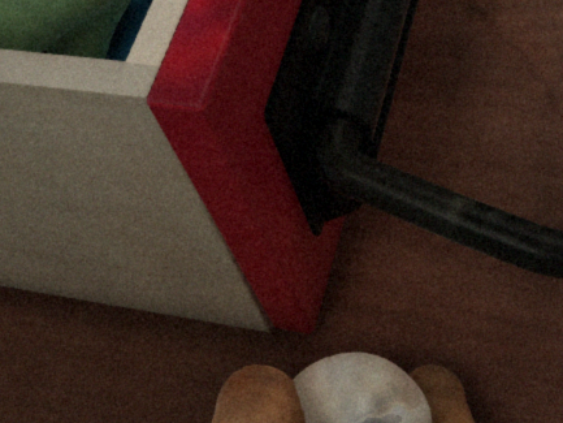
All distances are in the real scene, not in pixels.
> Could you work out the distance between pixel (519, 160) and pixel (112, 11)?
9.4 cm
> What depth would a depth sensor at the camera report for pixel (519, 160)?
21.6 cm
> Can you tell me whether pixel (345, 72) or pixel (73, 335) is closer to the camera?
Pixel (345, 72)
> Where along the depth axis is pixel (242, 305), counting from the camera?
19.8 cm
